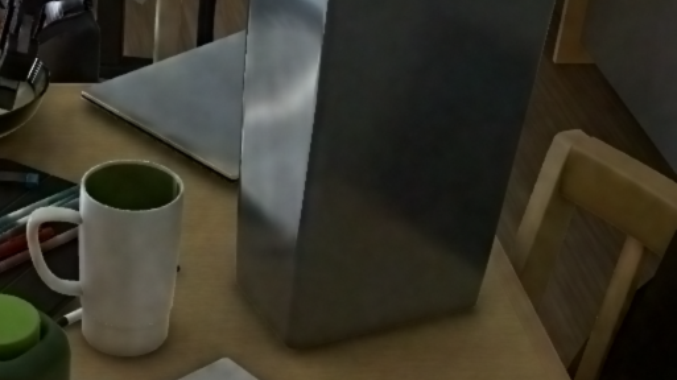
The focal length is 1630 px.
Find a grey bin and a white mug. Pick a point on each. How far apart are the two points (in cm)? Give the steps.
Grey bin: pixel (401, 190), depth: about 132.6 cm
White mug: pixel (133, 284), depth: about 131.4 cm
Offset across the image: about 23.1 cm
Depth offset = 132.6 - 131.4 = 1.2 cm
Distance = sqrt(offset across the image^2 + depth offset^2) = sqrt(23.1^2 + 1.2^2) = 23.1 cm
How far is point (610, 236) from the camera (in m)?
3.05
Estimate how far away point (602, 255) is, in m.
2.99
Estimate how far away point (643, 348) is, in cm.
146.1
